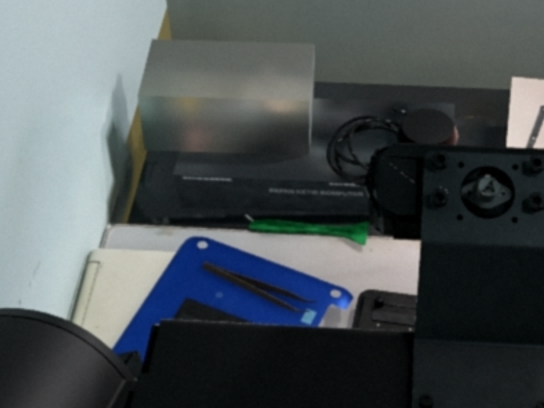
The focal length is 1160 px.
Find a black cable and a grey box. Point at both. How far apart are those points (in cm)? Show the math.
Black cable: pixel (342, 174), depth ≈ 117.8 cm
Grey box: pixel (226, 84), depth ≈ 116.8 cm
Offset across the image ≈ 14.8 cm
Depth offset = 117.8 - 116.8 = 1.0 cm
Total distance = √(offset across the image² + depth offset²) = √(14.8² + 1.0²) = 14.8 cm
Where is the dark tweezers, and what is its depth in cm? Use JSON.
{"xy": [251, 282], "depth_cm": 110.0}
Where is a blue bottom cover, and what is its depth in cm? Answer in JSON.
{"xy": [207, 291], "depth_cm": 109.2}
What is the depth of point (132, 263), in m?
1.13
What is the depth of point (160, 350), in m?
0.45
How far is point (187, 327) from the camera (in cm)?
45.4
